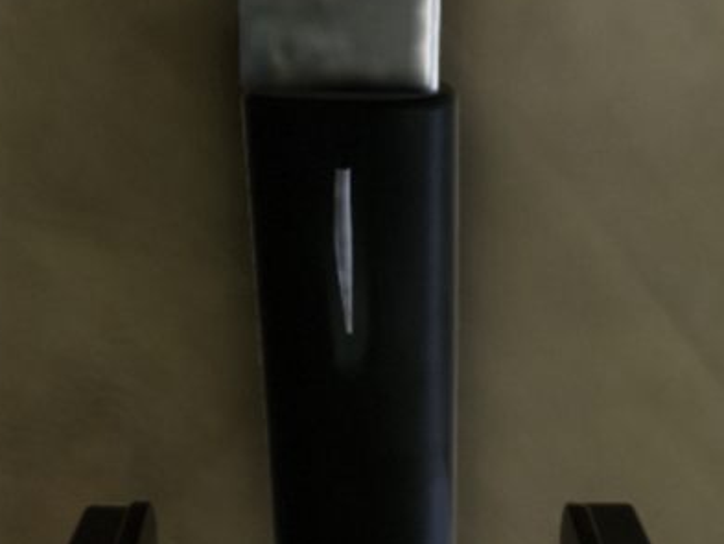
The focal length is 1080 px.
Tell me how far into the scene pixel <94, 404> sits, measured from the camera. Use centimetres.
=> 17.8 centimetres.
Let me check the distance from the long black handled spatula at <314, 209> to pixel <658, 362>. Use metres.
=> 0.055 metres.
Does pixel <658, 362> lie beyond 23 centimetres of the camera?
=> No.
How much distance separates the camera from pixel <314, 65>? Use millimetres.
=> 129 millimetres.
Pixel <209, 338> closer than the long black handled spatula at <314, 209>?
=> No.
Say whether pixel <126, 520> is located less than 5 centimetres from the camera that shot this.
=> No.
